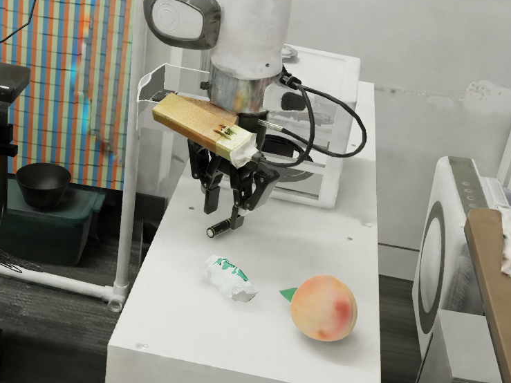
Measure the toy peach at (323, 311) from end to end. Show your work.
Physical size ≈ 7.3 cm
Endpoints: (309, 277), (336, 340)
Size in pixels = √((336 - 309)² + (340 - 277)²) = 69 px
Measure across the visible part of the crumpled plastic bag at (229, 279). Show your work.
Physical size ≈ 3.6 cm
Endpoints: (221, 293), (238, 268)
Size in pixels = √((238 - 221)² + (293 - 268)²) = 30 px
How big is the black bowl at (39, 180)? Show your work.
Physical size ≈ 13.1 cm
Endpoints: (18, 185), (67, 185)
Size in pixels = 67 - 18 = 49 px
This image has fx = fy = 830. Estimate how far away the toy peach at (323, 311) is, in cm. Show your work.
Depth = focal length · physical size / size in pixels = 830 · 7.3 / 69 = 87.8 cm
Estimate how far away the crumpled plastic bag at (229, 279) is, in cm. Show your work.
Depth = focal length · physical size / size in pixels = 830 · 3.6 / 30 = 99.6 cm
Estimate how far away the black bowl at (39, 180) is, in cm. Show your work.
Depth = focal length · physical size / size in pixels = 830 · 13.1 / 49 = 221.9 cm
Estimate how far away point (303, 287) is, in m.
0.919
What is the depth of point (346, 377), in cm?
88.8
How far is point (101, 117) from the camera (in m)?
2.315
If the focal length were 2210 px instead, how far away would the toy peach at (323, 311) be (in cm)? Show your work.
Depth = focal length · physical size / size in pixels = 2210 · 7.3 / 69 = 233.8 cm
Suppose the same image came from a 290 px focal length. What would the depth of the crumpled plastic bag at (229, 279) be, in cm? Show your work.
Depth = focal length · physical size / size in pixels = 290 · 3.6 / 30 = 34.8 cm
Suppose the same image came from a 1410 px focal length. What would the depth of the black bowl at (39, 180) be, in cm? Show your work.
Depth = focal length · physical size / size in pixels = 1410 · 13.1 / 49 = 377.0 cm
